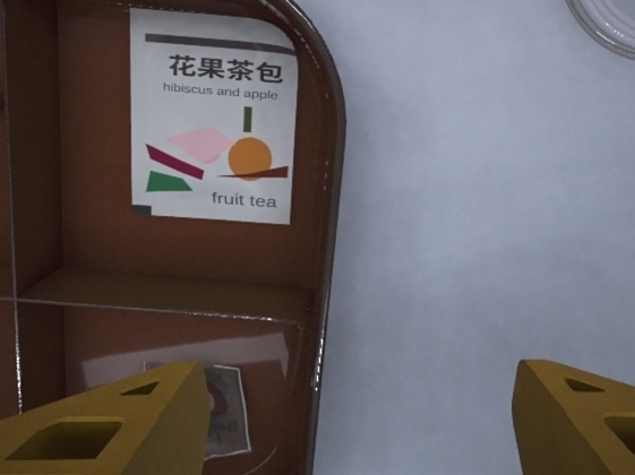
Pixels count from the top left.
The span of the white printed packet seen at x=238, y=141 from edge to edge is 69 millimetres.
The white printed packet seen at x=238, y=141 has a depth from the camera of 222 millimetres.
